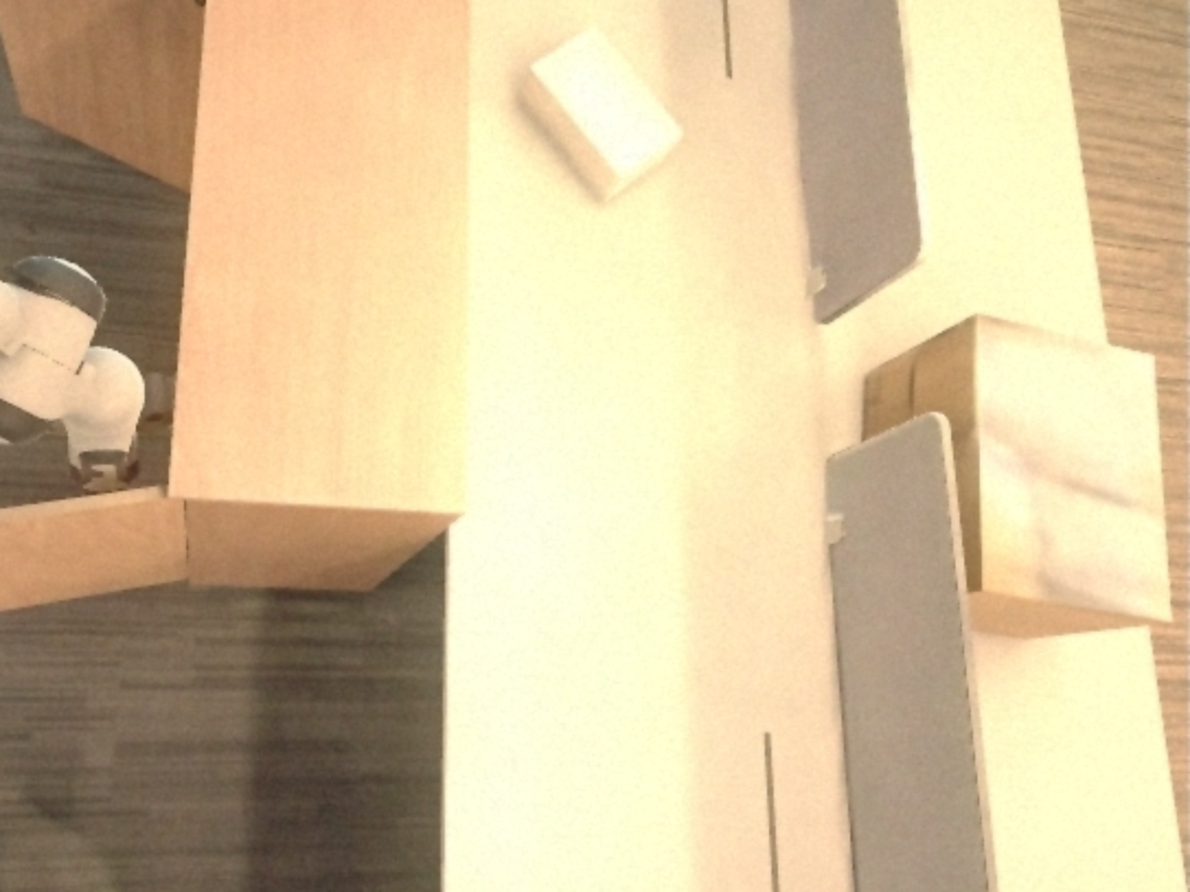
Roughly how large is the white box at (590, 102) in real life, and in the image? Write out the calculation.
Actual size ≈ 25.6 cm
Opposite edges: (550, 54), (646, 170)
Apparent size = √((646 - 550)² + (170 - 54)²) = 151 px
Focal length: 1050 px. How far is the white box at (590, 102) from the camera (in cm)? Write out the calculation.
Distance from the camera = focal length · actual size / apparent size = 1050 · 25.6 / 151 = 178.0 cm
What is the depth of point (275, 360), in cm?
148.1
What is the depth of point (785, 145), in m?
1.997
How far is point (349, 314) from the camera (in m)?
1.526
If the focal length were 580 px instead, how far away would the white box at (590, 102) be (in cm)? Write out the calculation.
Distance from the camera = focal length · actual size / apparent size = 580 · 25.6 / 151 = 98.3 cm
